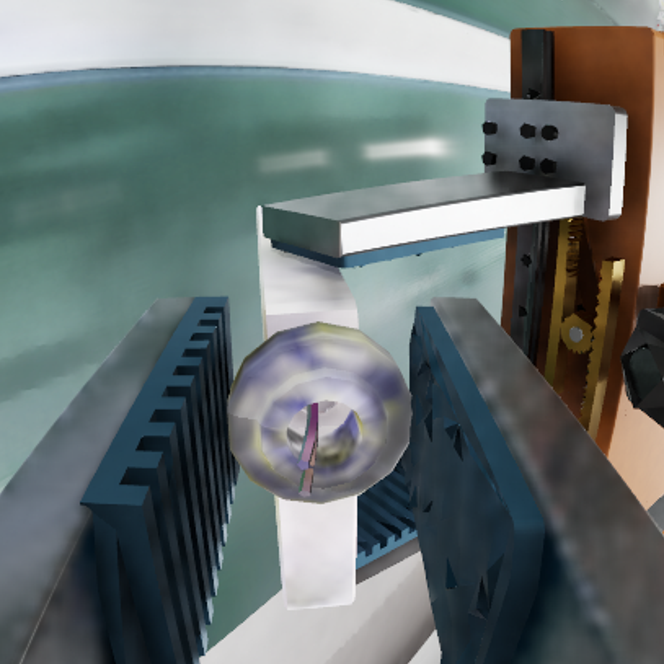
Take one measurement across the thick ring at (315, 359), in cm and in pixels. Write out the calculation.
Physical span ≈ 2.1 cm
Opposite edges: (228, 402), (410, 423)
Apparent span = sqrt((410 - 228)^2 + (423 - 402)^2) = 183 px
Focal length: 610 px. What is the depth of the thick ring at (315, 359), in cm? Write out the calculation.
Depth = focal length * physical span / apparent span = 610 * 2.1 / 183 = 7.0 cm
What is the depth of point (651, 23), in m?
1.066
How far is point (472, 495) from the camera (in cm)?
4.2
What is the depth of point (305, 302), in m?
0.082
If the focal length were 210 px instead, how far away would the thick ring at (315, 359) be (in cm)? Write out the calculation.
Depth = focal length * physical span / apparent span = 210 * 2.1 / 183 = 2.4 cm
